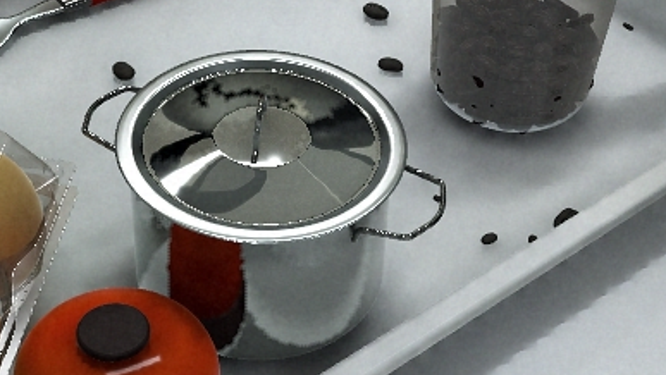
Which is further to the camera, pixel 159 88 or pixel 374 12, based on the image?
pixel 374 12

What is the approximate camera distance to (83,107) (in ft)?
1.912

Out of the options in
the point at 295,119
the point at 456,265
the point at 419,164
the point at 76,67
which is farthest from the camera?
the point at 76,67

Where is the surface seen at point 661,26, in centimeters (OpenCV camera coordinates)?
(15.3, -7.5, 63.0)

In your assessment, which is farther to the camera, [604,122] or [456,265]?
[604,122]

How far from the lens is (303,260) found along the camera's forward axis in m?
0.449

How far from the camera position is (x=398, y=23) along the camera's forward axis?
0.638 meters

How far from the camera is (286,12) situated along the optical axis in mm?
640

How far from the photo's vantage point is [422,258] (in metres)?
0.524

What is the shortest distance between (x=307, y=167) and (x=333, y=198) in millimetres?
15

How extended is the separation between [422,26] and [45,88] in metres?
0.175

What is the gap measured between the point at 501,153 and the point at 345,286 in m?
0.131

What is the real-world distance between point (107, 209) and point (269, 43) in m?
0.127

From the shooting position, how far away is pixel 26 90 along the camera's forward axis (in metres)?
0.590

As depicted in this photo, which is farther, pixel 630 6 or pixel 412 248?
pixel 630 6

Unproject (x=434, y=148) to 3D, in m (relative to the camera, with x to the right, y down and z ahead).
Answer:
(0.043, -0.016, 0.572)

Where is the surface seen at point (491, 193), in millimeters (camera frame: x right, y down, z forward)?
(65, 2, 553)

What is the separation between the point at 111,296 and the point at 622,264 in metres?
0.205

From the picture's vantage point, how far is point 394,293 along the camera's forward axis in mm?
510

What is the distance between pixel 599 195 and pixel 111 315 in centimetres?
21.9

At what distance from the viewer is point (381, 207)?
0.466m

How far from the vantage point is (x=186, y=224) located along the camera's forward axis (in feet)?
1.428

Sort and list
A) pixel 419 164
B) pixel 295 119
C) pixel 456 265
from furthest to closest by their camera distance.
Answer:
pixel 419 164 > pixel 456 265 > pixel 295 119
